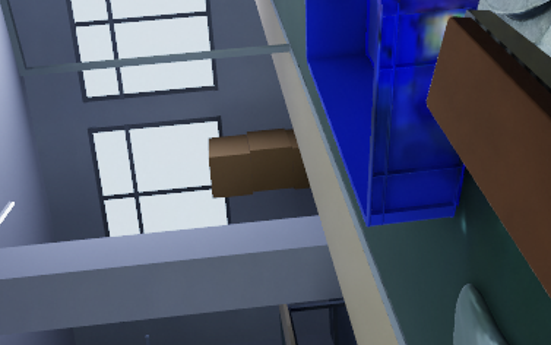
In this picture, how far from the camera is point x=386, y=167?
about 0.810 m
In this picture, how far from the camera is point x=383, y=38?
about 0.693 m
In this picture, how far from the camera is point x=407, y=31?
about 0.690 m
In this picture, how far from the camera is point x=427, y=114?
about 0.773 m
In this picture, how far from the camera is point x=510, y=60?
about 0.071 m
